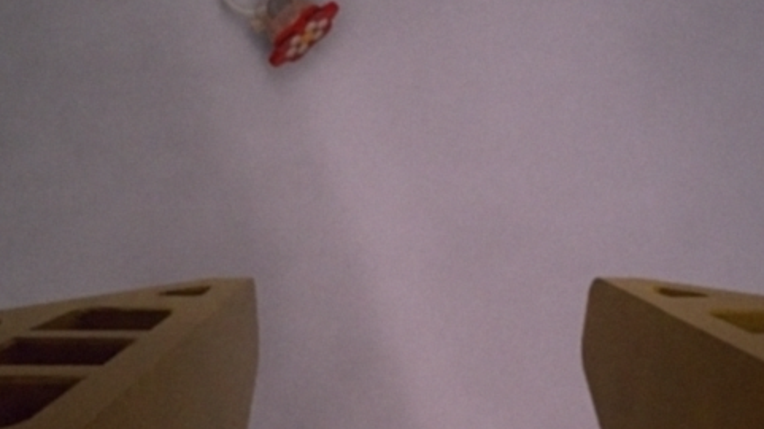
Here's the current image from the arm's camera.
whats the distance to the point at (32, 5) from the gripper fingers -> I'd put it at 6.5 in.
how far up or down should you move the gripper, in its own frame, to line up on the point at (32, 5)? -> The up/down offset of the point at (32, 5) from the tool axis, in the tool frame, is 0.7 in up.
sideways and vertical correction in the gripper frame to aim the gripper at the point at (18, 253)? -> Move the gripper 4.4 in left and 2.0 in down.
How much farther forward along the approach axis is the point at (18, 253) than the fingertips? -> The point at (18, 253) is 4.2 in ahead.
